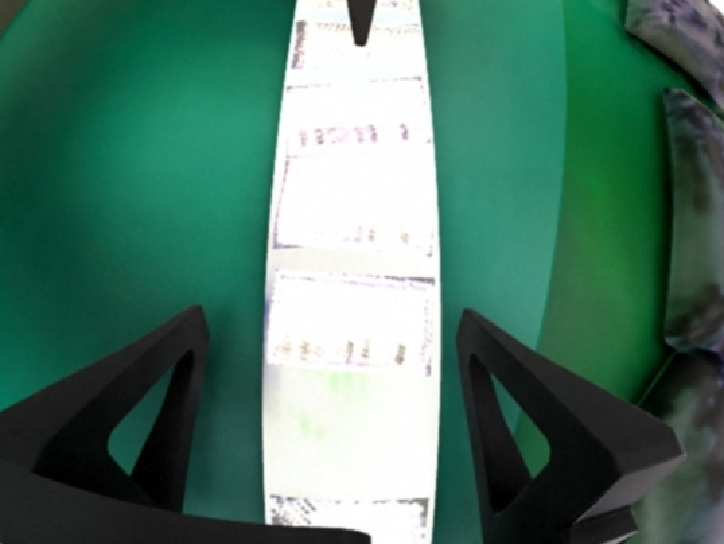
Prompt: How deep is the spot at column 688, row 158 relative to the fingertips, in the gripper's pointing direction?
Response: 6.6 cm

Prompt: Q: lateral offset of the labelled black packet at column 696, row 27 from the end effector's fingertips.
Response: right by 25.7 cm

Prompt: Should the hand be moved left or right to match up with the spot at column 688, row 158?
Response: right

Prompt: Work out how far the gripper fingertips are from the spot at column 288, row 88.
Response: 9.8 cm

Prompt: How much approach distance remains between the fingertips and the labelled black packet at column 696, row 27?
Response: 13.2 cm

